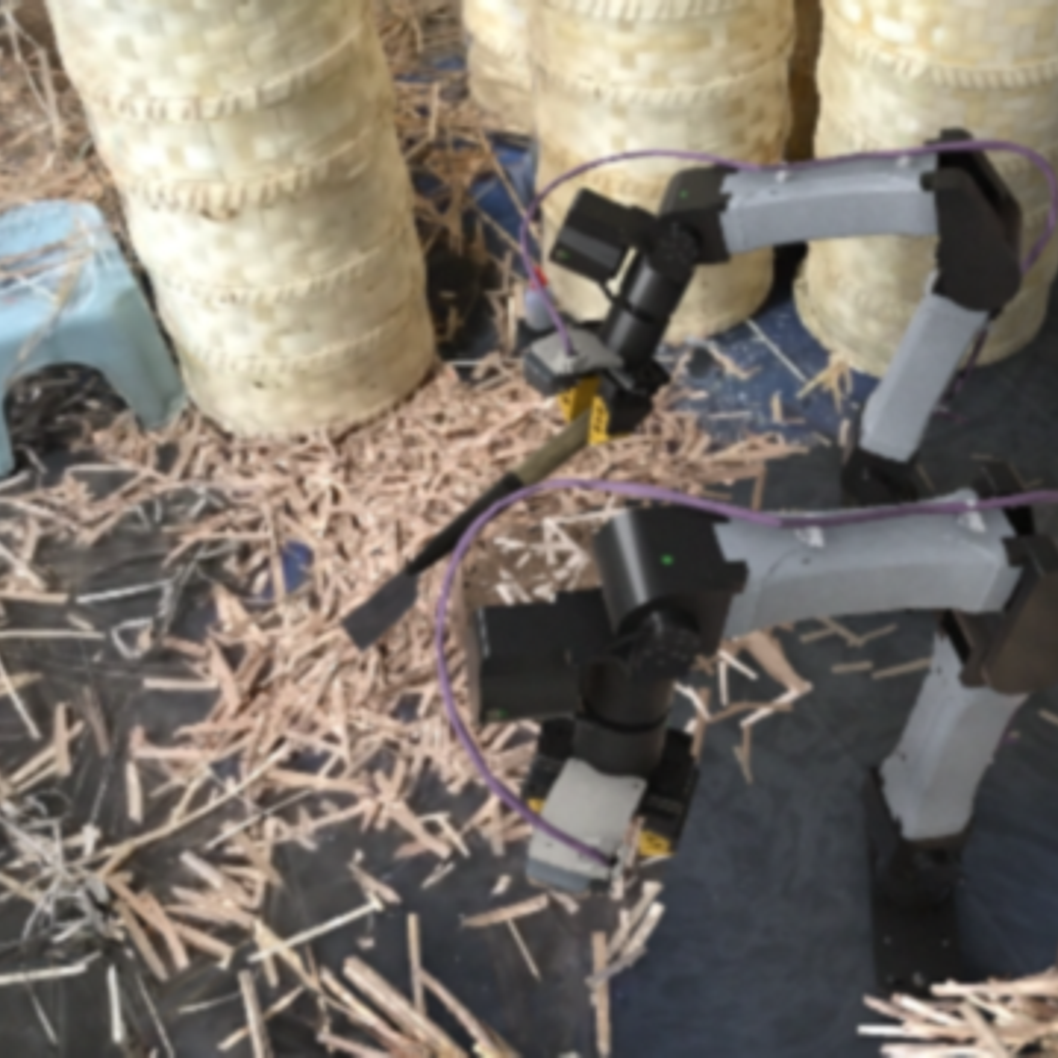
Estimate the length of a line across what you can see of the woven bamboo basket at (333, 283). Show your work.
Real size ≈ 28.8 cm
Opposite edges: (130, 237), (408, 170)
Size in pixels = sqrt((408 - 130)^2 + (237 - 170)^2) = 286 px
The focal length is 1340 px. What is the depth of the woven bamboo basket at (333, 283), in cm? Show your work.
Distance from the camera = focal length * real size / size in pixels = 1340 * 28.8 / 286 = 134.9 cm
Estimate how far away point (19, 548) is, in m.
1.38
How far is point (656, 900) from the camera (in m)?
1.14
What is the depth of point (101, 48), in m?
1.16
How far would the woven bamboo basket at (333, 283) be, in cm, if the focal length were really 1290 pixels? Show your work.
Distance from the camera = focal length * real size / size in pixels = 1290 * 28.8 / 286 = 129.9 cm
